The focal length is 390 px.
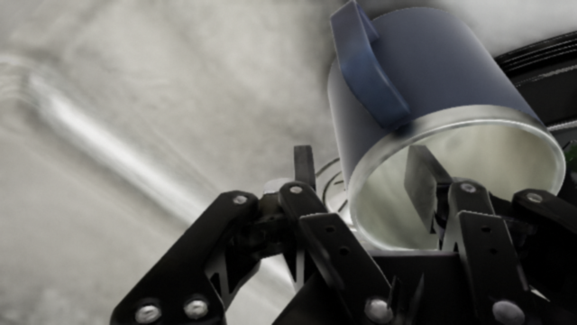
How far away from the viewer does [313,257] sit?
0.319 ft

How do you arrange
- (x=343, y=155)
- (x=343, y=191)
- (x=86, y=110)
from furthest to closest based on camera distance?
1. (x=343, y=191)
2. (x=86, y=110)
3. (x=343, y=155)

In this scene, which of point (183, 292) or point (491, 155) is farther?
point (491, 155)

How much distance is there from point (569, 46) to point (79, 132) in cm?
30.0

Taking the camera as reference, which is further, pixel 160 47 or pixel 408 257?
pixel 160 47

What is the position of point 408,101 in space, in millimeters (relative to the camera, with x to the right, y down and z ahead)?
(48, -24, 155)

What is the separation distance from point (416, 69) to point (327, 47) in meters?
0.07

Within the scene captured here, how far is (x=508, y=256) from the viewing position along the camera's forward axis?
91 mm

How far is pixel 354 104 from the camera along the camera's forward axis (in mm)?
182

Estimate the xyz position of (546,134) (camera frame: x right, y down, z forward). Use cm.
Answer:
(9.5, -1.0, 14.2)

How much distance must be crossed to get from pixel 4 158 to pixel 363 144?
190mm

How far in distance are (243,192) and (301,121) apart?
14.4 centimetres

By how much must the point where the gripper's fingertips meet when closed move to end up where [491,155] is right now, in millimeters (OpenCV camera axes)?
(78, -4, 32)

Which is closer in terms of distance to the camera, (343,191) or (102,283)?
(102,283)

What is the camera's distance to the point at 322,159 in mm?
291

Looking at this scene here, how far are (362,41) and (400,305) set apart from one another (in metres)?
0.10

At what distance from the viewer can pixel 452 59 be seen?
16.6 cm

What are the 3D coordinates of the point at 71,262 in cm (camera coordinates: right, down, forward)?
(-12.1, 5.6, 21.5)

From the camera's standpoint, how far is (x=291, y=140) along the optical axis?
0.902 ft

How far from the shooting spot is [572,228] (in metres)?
0.11

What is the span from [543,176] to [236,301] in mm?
237

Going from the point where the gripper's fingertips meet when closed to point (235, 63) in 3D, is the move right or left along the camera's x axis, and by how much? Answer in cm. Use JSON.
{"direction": "left", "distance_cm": 6.3}

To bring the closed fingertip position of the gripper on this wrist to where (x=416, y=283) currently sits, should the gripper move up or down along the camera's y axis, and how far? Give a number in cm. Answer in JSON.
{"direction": "down", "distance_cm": 2.9}

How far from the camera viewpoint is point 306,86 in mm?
244

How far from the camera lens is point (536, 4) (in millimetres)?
211

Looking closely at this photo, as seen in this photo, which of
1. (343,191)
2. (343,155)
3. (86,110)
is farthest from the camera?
(343,191)

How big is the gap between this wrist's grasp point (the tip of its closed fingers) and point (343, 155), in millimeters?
11
